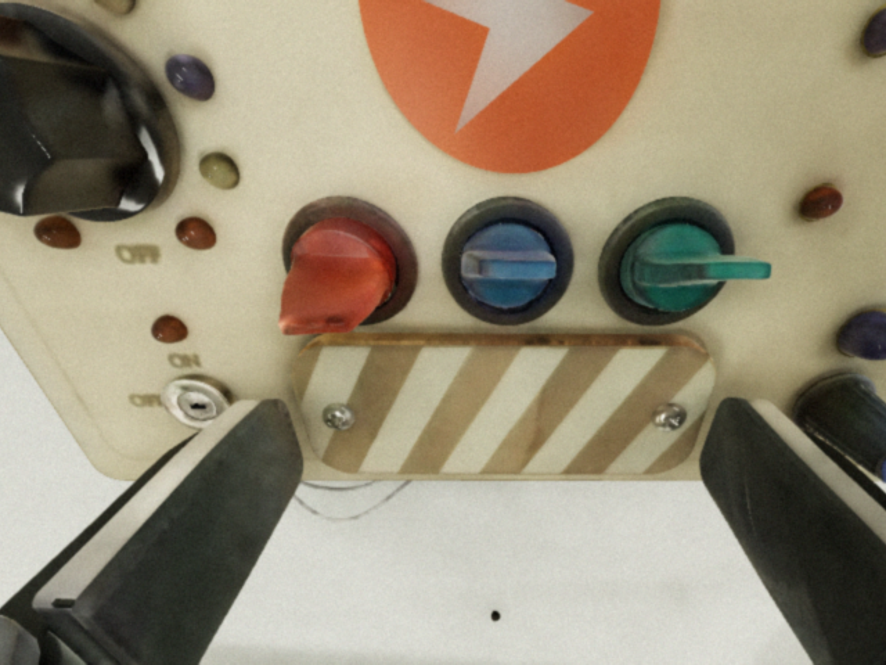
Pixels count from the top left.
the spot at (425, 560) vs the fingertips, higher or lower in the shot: Lower.
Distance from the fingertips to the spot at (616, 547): 11.1 centimetres.
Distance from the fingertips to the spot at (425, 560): 11.2 centimetres.
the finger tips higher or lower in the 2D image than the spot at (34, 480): Higher.
